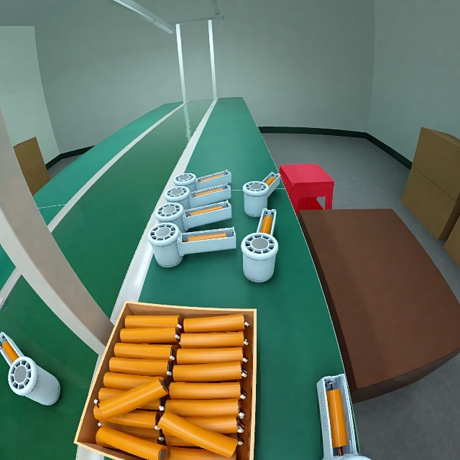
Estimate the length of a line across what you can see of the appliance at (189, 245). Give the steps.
Real size ≈ 14.3 cm
Edges: (150, 245), (235, 245)
Size in the image = 235 - 150 = 85 px
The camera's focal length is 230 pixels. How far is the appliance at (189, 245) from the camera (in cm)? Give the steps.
Depth = focal length × real size / size in the image = 230 × 14.3 / 85 = 38.7 cm
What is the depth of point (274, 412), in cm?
20.6
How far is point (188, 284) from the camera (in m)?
0.370
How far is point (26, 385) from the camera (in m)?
0.159
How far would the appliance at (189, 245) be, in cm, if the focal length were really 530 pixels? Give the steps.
Depth = focal length × real size / size in the image = 530 × 14.3 / 85 = 89.2 cm
